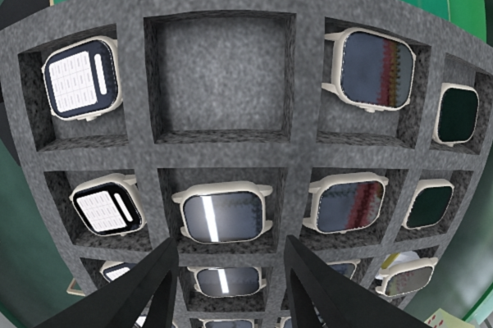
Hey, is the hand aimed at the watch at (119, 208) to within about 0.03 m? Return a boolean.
False
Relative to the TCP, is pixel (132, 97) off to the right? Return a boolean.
False
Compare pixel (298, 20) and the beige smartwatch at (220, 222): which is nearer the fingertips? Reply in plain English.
The beige smartwatch at (220, 222) is closer.
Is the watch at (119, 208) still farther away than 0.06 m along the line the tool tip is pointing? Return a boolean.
False
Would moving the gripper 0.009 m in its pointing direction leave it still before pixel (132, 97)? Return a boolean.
True
